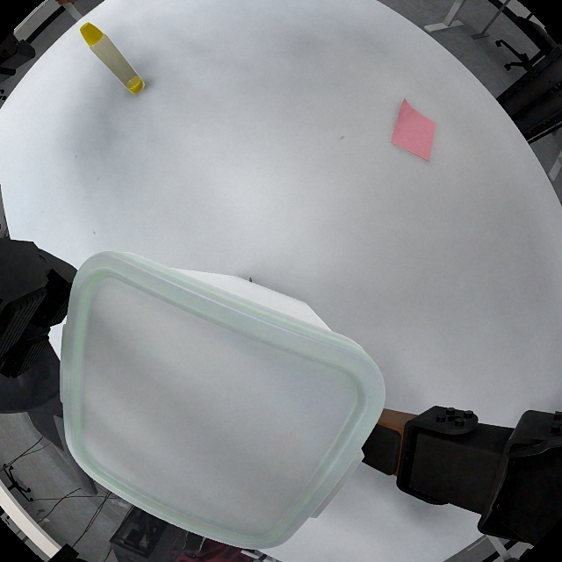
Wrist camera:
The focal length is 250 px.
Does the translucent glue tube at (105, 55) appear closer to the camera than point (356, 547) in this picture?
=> yep
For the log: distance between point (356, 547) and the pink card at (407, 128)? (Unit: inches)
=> 24.9 in
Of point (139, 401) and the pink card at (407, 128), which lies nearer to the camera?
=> point (139, 401)
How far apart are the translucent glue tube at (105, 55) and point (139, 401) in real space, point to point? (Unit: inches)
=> 13.3 in
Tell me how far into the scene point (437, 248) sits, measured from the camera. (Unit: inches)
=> 9.1 in
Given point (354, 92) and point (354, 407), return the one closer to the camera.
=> point (354, 407)
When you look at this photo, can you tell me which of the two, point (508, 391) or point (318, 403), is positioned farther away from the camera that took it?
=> point (508, 391)
